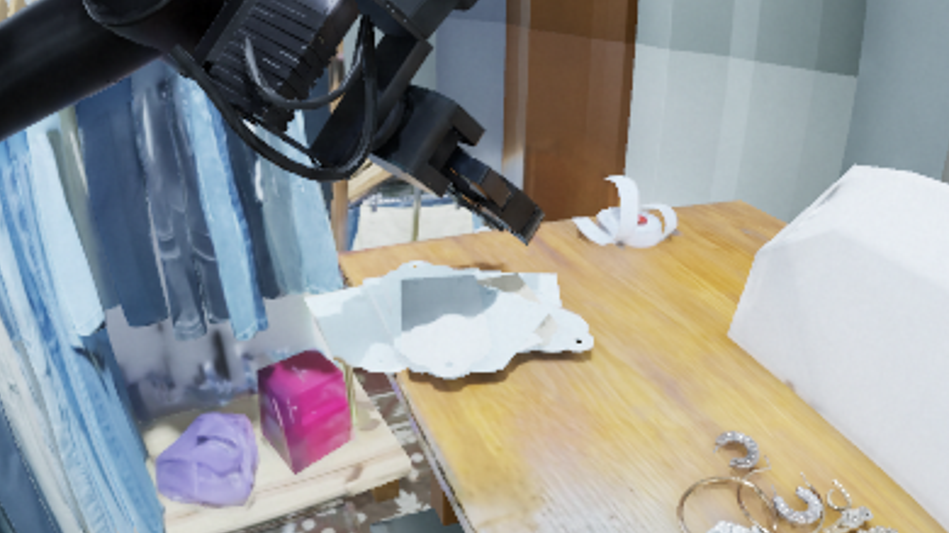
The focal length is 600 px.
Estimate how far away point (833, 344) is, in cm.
33.4
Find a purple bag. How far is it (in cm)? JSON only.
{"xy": [208, 466], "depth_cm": 124.7}
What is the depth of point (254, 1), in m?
0.280
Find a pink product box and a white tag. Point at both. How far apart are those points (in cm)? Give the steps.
Pink product box: at (305, 419), depth ≈ 143.6 cm
White tag: at (509, 312), depth ≈ 43.8 cm
Difference across the image ≈ 48.8 cm
Depth difference = 143.6 − 43.8 = 99.8 cm
Distance = √(difference across the image² + depth difference²) = √(48.8² + 99.8²) = 111.1 cm
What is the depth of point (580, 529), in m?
0.283
